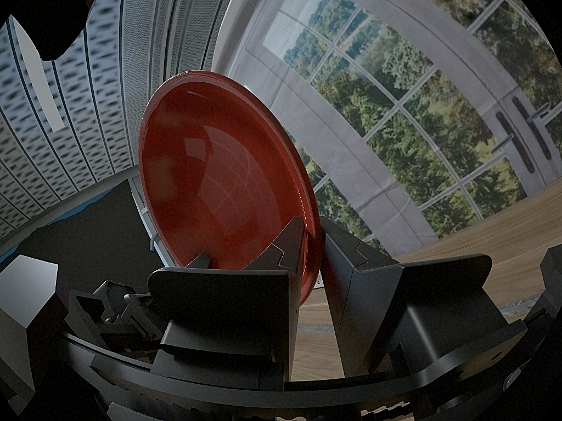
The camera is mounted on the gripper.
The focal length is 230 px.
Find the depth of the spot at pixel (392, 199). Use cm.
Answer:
49.6
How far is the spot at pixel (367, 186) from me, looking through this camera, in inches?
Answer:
20.8
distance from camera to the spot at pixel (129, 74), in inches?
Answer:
40.7
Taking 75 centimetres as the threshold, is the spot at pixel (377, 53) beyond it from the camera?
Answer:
no
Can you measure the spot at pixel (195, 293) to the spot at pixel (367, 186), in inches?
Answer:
21.4
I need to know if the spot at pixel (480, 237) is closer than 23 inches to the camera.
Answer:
yes
